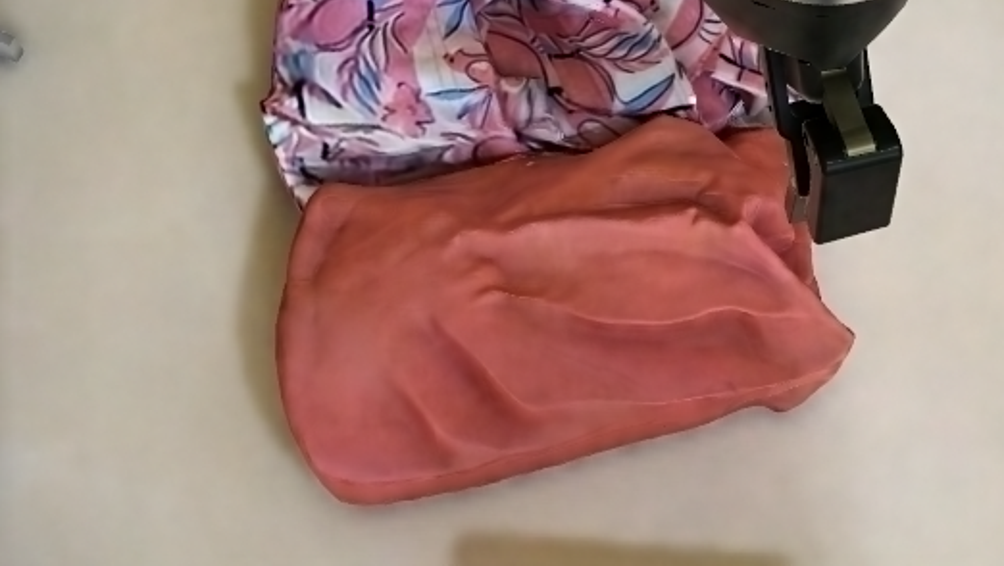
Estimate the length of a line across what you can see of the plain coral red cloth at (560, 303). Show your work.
True size ≈ 23.8 cm
Opposite edges: (275, 360), (811, 253)
Apparent size = sqrt((811 - 275)^2 + (360 - 253)^2) = 547 px
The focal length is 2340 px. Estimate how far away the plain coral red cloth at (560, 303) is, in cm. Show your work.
Distance from the camera = focal length * true size / apparent size = 2340 * 23.8 / 547 = 101.8 cm
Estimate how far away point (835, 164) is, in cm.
74.8
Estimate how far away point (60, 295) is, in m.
1.09
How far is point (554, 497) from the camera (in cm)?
105.8
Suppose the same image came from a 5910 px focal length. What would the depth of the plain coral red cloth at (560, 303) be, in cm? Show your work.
Distance from the camera = focal length * true size / apparent size = 5910 * 23.8 / 547 = 257.1 cm
